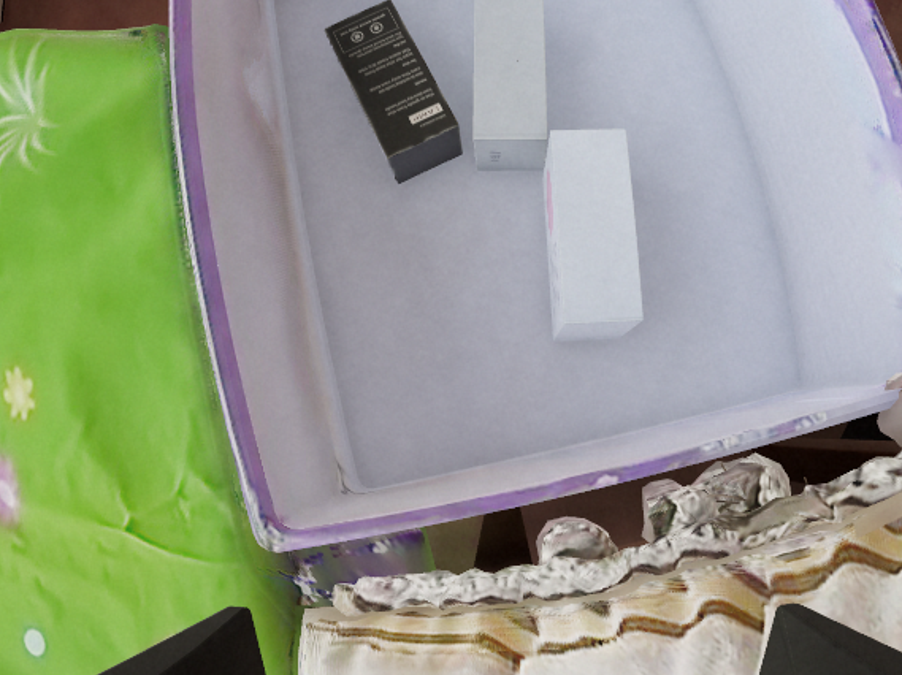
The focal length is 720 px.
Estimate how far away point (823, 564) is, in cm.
15.5
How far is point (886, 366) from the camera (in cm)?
26.3
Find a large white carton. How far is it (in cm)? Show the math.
Location: (600, 195)
Edges: (585, 130), (598, 338)
Apparent span = sqrt((598 - 585)^2 + (338 - 130)^2) = 208 px
Physical span ≈ 9.3 cm
Depth = focal length * physical span / apparent span = 720 * 9.3 / 208 = 32.2 cm
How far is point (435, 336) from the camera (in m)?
0.355
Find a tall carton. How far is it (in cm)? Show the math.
Location: (515, 91)
Edges: (473, 83), (544, 83)
Apparent span = 544 - 473 = 71 px
Physical span ≈ 3.3 cm
Depth = focal length * physical span / apparent span = 720 * 3.3 / 71 = 33.5 cm
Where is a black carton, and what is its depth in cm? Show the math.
Location: (384, 97)
Edges: (361, 107), (431, 72)
Apparent span = sqrt((431 - 361)^2 + (107 - 72)^2) = 78 px
Physical span ≈ 3.7 cm
Depth = focal length * physical span / apparent span = 720 * 3.7 / 78 = 34.2 cm
